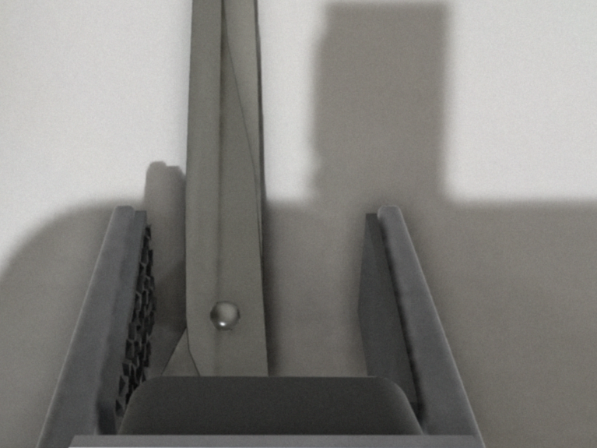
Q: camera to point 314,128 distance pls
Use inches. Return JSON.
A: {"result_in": 7.5}
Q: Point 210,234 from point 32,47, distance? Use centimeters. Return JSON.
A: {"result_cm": 5.8}
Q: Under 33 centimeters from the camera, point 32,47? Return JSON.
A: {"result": true}
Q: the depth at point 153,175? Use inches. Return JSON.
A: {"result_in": 7.3}
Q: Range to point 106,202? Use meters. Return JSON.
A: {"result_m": 0.185}
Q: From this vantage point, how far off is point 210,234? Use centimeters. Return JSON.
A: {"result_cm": 17.9}
